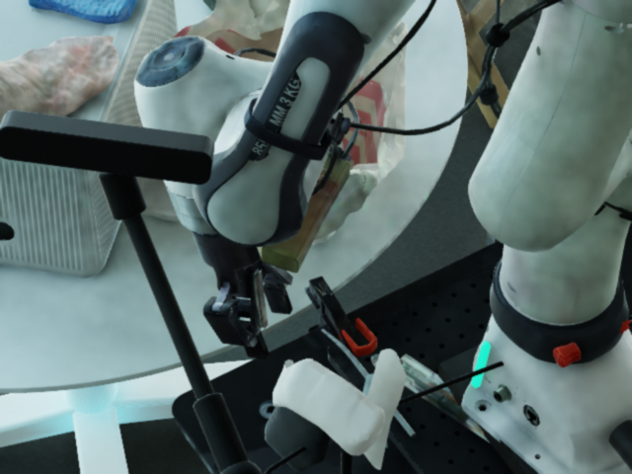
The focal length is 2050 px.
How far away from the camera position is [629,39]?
162.8 centimetres

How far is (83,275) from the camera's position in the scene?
2.196 metres

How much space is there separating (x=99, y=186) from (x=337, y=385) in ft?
1.521

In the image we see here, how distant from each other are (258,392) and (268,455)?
0.266ft

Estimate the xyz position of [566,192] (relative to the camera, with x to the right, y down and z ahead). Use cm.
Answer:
(20.8, -3.7, 170.6)

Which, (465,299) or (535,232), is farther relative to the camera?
(465,299)

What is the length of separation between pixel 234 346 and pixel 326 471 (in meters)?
0.193

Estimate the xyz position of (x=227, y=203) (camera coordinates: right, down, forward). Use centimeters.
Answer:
(-7.5, -2.8, 173.1)

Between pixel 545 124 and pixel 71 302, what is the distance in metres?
0.678

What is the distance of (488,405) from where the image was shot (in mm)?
2008

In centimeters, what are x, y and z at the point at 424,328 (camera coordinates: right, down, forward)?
(11.2, 9.4, 212.0)

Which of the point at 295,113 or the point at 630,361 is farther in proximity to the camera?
the point at 630,361

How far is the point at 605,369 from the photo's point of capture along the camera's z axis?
1.929 m

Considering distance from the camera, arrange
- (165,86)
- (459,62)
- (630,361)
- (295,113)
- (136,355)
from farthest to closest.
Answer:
(459,62)
(136,355)
(630,361)
(165,86)
(295,113)

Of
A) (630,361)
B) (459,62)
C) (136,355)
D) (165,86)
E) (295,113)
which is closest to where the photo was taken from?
(295,113)

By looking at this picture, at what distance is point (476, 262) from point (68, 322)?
1.448 feet

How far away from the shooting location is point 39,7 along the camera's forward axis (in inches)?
88.68

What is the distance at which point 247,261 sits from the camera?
6.317 ft

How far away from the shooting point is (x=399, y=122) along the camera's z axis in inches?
85.34

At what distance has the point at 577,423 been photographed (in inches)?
75.60

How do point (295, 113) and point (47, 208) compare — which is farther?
point (47, 208)

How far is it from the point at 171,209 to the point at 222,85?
41.6 cm

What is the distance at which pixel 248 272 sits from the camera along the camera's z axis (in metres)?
1.959
